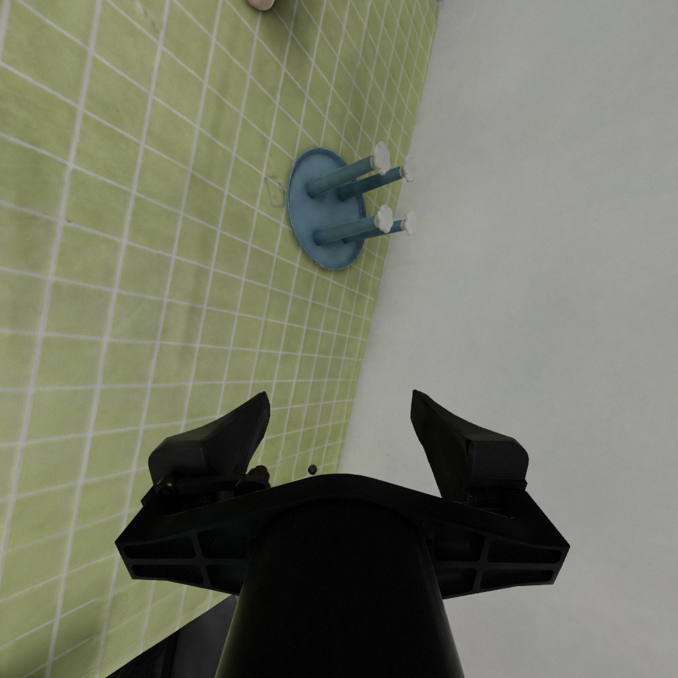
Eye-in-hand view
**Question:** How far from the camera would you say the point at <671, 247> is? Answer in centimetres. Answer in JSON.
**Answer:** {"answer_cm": 26.9}

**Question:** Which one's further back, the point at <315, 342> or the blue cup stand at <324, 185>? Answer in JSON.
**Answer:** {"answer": "point at <315, 342>"}

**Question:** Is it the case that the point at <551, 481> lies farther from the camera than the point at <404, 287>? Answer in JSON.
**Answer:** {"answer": false}

